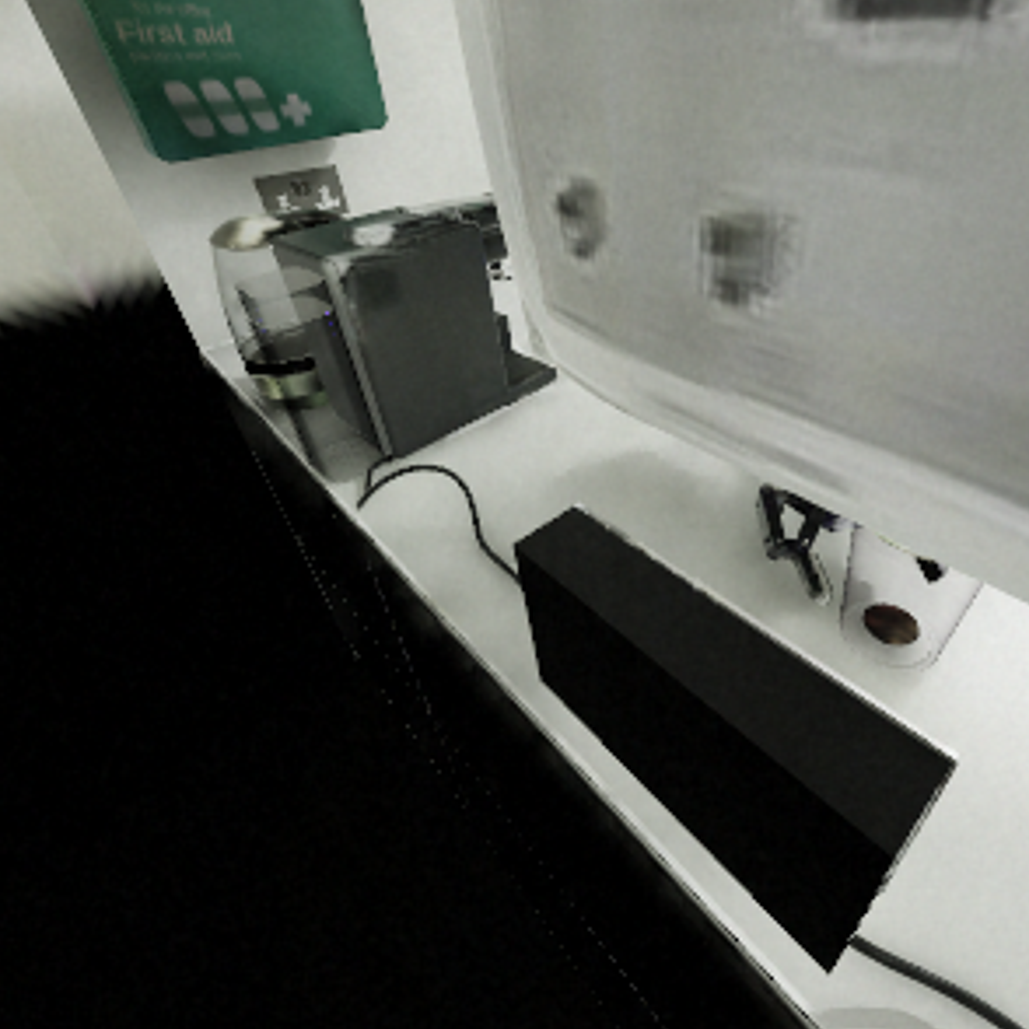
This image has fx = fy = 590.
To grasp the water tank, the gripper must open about 0.084 metres.
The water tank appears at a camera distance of 0.576 metres.
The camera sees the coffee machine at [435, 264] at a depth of 0.645 metres.
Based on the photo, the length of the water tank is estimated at 0.238 metres.
